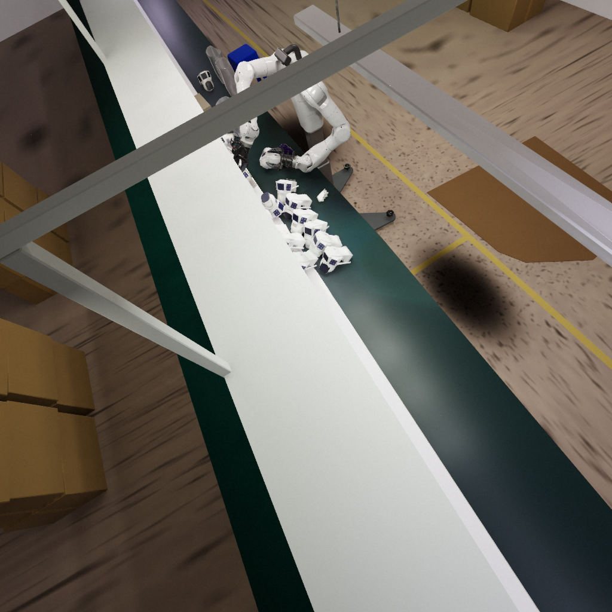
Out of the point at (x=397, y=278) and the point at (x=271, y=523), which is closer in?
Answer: The point at (x=271, y=523)
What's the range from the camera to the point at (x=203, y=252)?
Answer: 1.44 m
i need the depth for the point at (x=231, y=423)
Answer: 1.66 m
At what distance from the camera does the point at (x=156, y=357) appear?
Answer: 2.81 m
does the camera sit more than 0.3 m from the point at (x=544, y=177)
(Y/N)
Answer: Y
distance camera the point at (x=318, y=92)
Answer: 1.80 m
